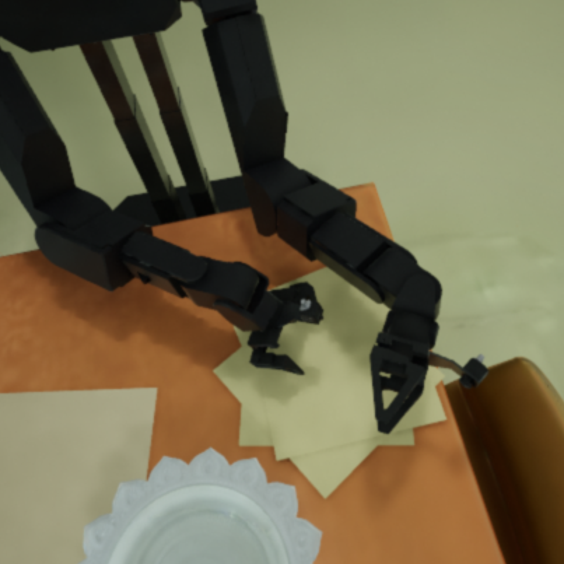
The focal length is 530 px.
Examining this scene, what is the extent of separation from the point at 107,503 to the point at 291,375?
346mm

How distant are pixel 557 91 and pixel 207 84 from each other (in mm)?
1519

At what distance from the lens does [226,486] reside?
0.685 m

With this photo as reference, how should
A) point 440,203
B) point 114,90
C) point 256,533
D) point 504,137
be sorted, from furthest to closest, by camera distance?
point 504,137, point 440,203, point 114,90, point 256,533

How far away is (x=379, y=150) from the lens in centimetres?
212.0

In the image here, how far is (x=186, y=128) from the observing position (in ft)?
3.762

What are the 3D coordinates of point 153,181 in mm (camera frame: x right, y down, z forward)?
(-304, -240, 1272)

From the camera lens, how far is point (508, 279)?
179.3 cm

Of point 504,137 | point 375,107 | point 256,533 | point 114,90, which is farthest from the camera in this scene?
point 375,107

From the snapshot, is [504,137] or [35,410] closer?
[35,410]

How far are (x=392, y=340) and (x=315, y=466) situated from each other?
0.293 meters

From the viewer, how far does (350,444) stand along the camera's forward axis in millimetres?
847

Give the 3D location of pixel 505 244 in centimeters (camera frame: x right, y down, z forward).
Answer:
(79.9, -13.5, 186.0)

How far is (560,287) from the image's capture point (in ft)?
5.776

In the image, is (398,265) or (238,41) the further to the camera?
(238,41)

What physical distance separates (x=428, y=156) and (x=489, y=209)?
0.330m

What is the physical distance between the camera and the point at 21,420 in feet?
3.012

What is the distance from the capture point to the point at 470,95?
2.225 m

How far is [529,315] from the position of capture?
5.651 feet

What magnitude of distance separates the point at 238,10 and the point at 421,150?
4.866ft

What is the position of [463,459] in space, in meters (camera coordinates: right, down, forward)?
(0.284, 0.277, 0.823)

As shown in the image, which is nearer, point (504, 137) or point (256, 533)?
point (256, 533)

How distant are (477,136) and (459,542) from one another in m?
1.741
